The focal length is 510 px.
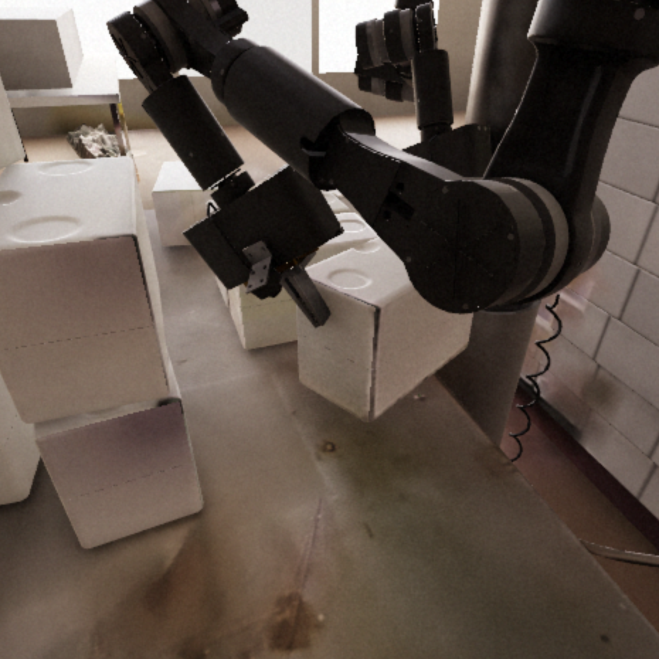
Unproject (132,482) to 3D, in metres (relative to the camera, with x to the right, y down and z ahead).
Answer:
(-0.182, 0.142, 0.472)

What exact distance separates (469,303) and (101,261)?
0.849ft

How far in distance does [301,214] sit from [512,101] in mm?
370

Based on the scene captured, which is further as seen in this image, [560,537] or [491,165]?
[560,537]

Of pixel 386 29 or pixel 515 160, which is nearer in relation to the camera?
pixel 515 160

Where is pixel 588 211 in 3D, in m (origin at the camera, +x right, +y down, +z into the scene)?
(0.163, -0.074, 0.314)

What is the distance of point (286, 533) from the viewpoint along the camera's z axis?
1.677 feet

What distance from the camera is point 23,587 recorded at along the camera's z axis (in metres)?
0.465

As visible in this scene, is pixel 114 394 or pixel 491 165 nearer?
pixel 491 165

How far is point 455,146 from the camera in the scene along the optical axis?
2.048 feet

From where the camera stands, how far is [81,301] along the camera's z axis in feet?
1.239

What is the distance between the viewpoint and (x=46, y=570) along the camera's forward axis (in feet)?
1.570

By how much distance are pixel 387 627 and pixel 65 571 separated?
11.87 inches

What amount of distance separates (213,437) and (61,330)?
10.89 inches

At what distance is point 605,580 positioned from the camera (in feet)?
1.541

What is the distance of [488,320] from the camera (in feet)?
2.610

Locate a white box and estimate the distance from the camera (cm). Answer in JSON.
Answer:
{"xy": [329, 373], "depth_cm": 58.5}

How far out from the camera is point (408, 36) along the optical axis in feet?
2.125
